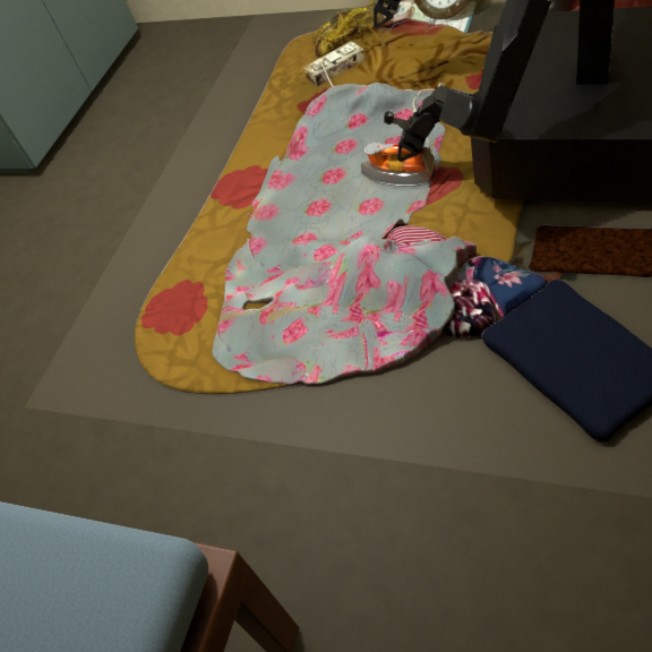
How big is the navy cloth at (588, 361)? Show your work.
Actual span ≈ 39.3 cm
Opposite edges: (522, 303), (645, 410)
Span in the image = sqrt((645 - 522)^2 + (410 - 303)^2) = 163 px
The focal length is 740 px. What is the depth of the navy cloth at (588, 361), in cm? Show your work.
Distance = focal length * actual span / span in the image = 740 * 39.3 / 163 = 178.4 cm
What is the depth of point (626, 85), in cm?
195.9
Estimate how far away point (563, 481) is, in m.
1.57
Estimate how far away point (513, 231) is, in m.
2.04
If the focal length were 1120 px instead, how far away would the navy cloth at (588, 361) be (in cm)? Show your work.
Distance = focal length * actual span / span in the image = 1120 * 39.3 / 163 = 270.0 cm
